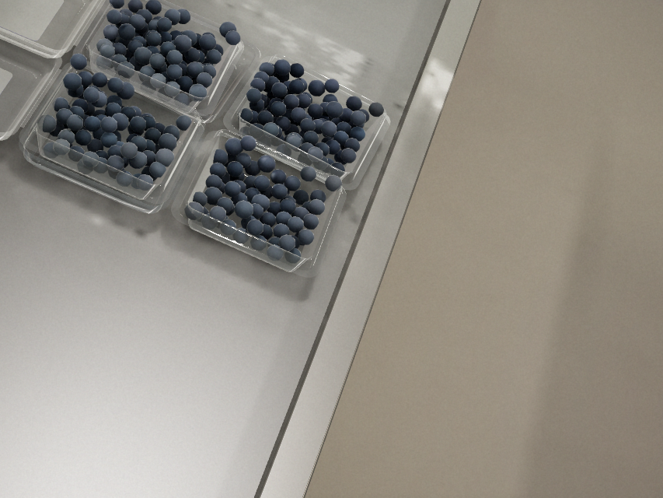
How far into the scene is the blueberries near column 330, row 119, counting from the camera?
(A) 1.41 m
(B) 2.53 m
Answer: (A)
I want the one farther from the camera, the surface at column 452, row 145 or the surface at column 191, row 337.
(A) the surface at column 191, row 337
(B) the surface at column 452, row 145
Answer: (B)
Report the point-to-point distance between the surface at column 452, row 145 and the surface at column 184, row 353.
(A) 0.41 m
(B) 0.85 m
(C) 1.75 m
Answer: (C)
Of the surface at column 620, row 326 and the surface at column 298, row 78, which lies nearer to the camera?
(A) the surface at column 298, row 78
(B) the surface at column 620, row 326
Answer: (A)
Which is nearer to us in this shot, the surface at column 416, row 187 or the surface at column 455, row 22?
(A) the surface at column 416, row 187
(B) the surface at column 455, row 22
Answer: (B)
